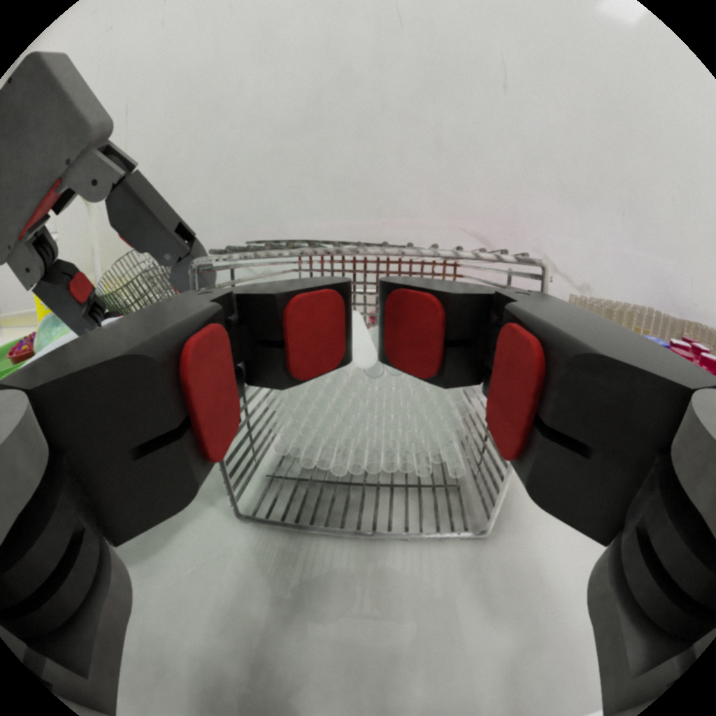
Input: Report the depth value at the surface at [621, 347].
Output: That's 4.9 centimeters.
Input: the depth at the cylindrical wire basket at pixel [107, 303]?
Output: The cylindrical wire basket at pixel [107, 303] sits about 41.0 centimeters away.
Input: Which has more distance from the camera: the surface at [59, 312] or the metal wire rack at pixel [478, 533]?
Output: The surface at [59, 312], by depth.
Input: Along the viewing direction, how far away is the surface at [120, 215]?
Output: Close to 18.2 centimeters.
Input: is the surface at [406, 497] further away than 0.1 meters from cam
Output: yes
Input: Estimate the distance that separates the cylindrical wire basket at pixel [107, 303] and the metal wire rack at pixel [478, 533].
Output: Estimated: 59.5 centimeters.
